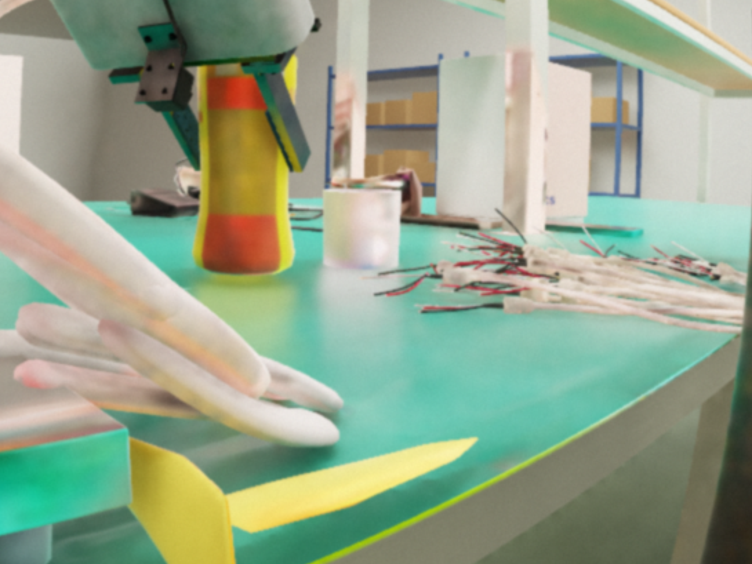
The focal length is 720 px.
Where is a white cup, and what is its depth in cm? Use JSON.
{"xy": [351, 211], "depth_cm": 55.8}
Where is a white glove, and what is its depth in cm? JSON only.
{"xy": [188, 366], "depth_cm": 15.6}
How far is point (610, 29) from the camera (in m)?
1.564
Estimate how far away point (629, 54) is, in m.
1.833
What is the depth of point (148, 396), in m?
0.165
